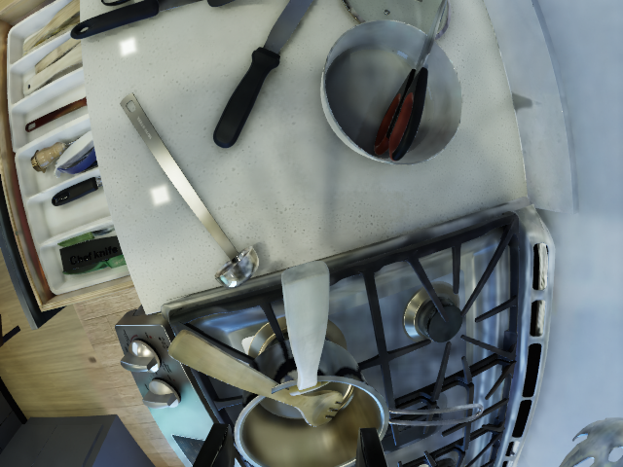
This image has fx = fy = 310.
* **fingertip-to-gas stove seen at column 447, row 239 lateral offset:** 18.5 cm right
* **the steel ladle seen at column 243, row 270 separation from fingertips:** 24.4 cm
* **remaining stroke from fingertips to the long pale spoon seen at column 303, row 292:** 1.8 cm
